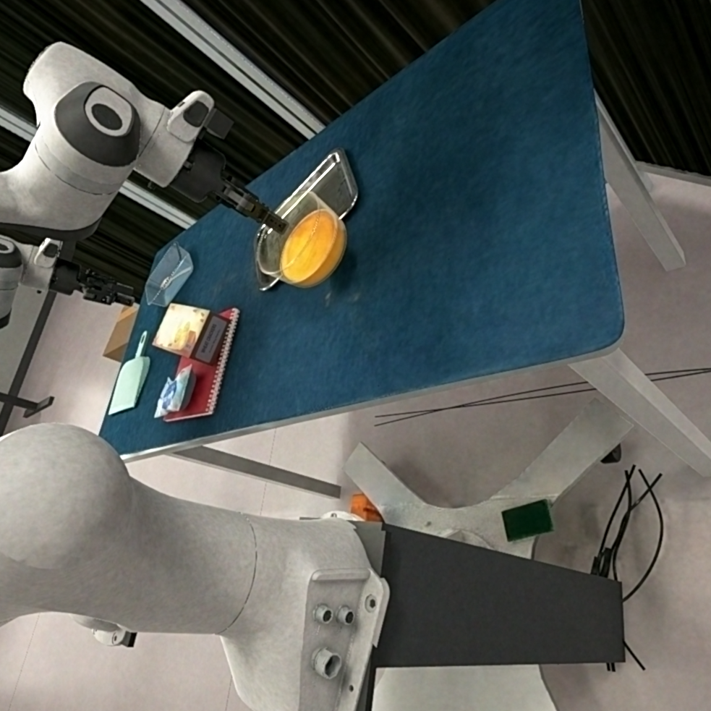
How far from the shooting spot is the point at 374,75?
1.069 meters

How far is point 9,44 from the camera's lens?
104.9 cm

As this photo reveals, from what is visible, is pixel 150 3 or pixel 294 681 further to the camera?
pixel 150 3

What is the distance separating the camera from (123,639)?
0.832 metres

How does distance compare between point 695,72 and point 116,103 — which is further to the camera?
point 695,72

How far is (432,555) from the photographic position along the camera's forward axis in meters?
0.626

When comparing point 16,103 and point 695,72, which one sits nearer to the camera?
point 695,72

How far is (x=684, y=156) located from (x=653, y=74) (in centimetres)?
24.4

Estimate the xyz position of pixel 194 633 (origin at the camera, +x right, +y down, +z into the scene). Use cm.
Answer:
(-14.0, 24.2, 45.8)

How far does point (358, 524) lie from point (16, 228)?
0.516 metres

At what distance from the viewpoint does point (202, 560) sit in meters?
0.432

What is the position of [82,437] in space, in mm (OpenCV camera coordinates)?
(-177, 53, 340)

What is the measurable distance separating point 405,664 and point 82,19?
1.206 meters

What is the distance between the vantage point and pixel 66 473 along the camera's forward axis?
31.3 centimetres

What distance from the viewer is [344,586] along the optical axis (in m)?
0.522

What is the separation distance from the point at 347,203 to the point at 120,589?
662 millimetres

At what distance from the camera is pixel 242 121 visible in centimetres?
118.1

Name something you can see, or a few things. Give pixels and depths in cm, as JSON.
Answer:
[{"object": "clear plastic container", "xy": [169, 265], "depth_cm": 129.9}, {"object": "light green dustpan", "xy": [127, 378], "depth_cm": 122.5}]
